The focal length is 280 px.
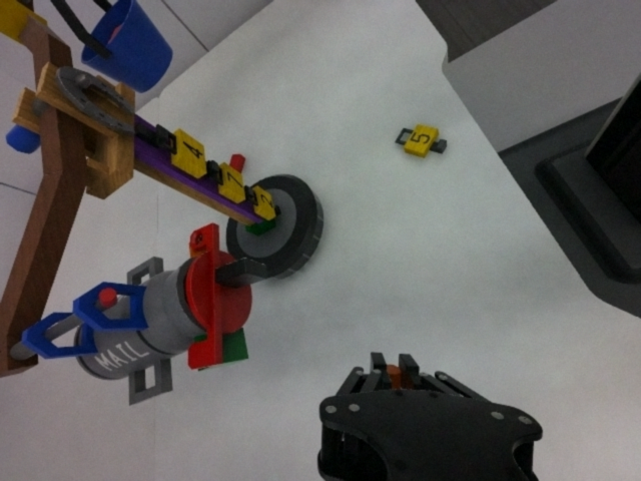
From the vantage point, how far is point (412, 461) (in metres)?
0.091

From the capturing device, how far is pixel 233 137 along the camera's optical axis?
0.539 metres

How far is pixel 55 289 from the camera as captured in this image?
67.9 cm

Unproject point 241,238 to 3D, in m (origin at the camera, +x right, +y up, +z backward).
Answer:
(-0.115, 0.002, -0.403)

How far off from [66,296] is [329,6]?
2.789 ft

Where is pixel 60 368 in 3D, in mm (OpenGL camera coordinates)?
(-540, -265, -572)

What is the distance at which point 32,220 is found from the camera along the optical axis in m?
0.172

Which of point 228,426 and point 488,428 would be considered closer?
point 488,428

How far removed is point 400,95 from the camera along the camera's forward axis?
1.293 feet

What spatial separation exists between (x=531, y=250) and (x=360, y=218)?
0.186 m

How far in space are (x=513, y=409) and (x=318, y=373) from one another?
0.795 ft

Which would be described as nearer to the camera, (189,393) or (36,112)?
(36,112)

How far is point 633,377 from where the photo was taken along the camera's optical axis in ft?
0.716

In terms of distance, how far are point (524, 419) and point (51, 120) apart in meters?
0.307

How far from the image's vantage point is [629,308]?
535mm

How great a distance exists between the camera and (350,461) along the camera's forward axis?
11.4 cm

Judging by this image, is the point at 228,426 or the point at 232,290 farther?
the point at 228,426
